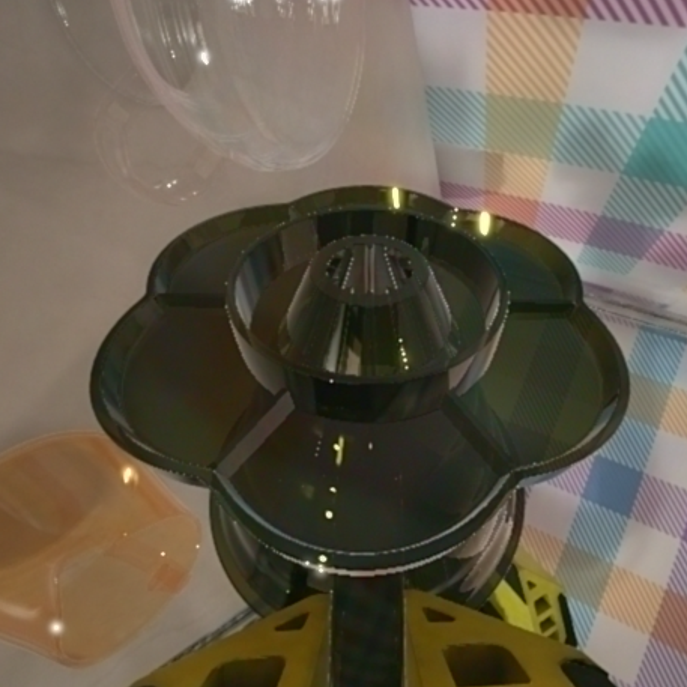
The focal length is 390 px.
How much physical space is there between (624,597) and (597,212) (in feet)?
2.168

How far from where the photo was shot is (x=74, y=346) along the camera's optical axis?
23.0 cm

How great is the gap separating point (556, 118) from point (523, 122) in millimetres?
39

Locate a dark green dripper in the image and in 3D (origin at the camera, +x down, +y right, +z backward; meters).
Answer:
[384, 391], at (0.008, 0.007, -0.057)

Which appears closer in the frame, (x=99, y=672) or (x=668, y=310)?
(x=99, y=672)

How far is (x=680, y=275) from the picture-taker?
55.6cm

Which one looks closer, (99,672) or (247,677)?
(247,677)

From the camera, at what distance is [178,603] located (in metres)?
0.394

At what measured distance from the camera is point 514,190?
570 millimetres

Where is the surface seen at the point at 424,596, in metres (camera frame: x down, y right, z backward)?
(0.050, 0.017, -0.071)

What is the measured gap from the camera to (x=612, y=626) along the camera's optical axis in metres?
0.592

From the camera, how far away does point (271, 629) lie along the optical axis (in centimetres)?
6.5

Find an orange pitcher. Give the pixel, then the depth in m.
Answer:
(72, 537), 0.177 m

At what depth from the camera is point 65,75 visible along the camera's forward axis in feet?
0.628

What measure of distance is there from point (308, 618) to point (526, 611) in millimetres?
176

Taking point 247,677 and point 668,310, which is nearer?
point 247,677

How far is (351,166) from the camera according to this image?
401mm

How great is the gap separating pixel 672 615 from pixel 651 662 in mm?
87

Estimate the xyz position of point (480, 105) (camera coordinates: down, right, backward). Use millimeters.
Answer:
(-281, 174, -466)
